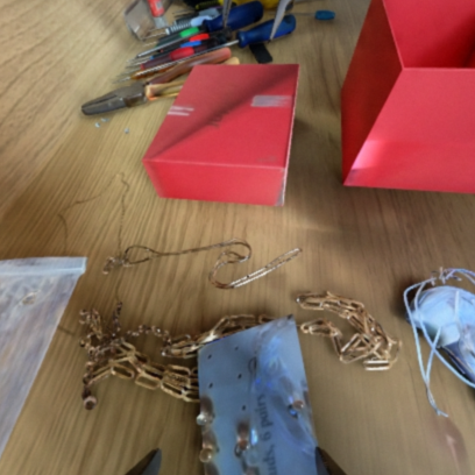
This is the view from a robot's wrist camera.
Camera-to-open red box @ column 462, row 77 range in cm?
11.8 cm.
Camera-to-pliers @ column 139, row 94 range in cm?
26.0 cm.
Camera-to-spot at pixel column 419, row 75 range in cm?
12.0 cm.
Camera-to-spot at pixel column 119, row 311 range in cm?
14.8 cm.
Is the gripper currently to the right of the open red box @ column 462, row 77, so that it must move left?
Nope.
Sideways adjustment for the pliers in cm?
Left 11.2 cm.
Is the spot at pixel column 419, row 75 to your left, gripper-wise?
Nope.
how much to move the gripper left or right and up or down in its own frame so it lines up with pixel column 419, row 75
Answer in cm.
Right 8.5 cm; up 15.5 cm.
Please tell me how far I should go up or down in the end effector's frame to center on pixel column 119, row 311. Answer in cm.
Up 3.7 cm.
